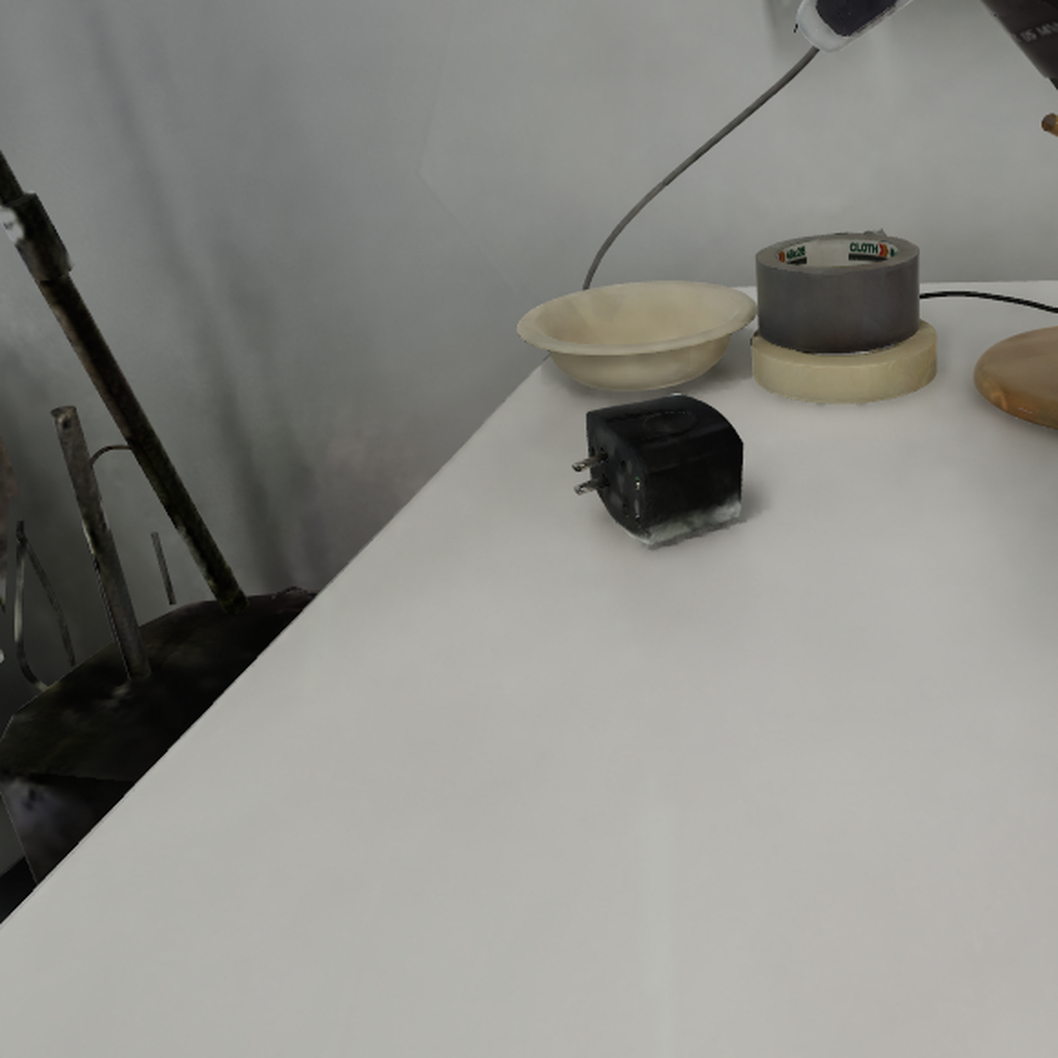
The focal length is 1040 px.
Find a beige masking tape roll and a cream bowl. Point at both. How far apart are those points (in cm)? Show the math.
Beige masking tape roll: pixel (864, 385), depth ≈ 60.4 cm
Cream bowl: pixel (681, 345), depth ≈ 61.8 cm
Difference across the image ≈ 10.9 cm
Depth difference = 61.8 - 60.4 = 1.4 cm
Straight-line distance = √(difference across the image² + depth difference²) = √(10.9² + 1.4²) = 11.0 cm
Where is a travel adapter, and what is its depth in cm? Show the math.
Position in the image: (632, 465)
Opposite edges: (573, 486), (742, 453)
Size in the image = √((742 - 573)² + (486 - 453)²) = 172 px
Actual size ≈ 8.2 cm
Distance = focal length × actual size / size in the image = 1040 × 8.2 / 172 = 49.6 cm
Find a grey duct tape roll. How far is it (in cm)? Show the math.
Position in the image: (865, 310)
Opposite edges: (757, 295), (919, 288)
Size in the image = √((919 - 757)² + (295 - 288)²) = 162 px
Actual size ≈ 9.8 cm
Distance = focal length × actual size / size in the image = 1040 × 9.8 / 162 = 62.9 cm
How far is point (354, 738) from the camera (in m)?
0.360
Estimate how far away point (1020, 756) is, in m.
0.326
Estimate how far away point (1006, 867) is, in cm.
28.6
